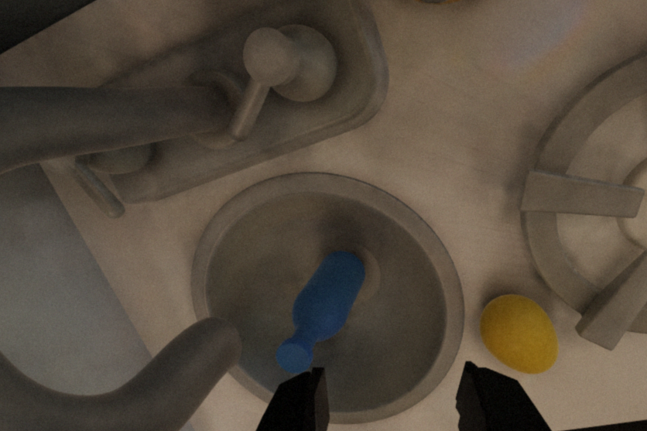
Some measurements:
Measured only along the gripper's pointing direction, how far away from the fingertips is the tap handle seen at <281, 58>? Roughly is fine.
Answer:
~7 centimetres
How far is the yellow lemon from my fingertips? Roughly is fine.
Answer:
~9 centimetres
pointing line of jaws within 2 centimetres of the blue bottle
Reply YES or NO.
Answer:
NO
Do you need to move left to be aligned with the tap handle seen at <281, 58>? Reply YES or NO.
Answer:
YES
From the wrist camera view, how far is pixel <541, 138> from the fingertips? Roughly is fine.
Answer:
~13 centimetres
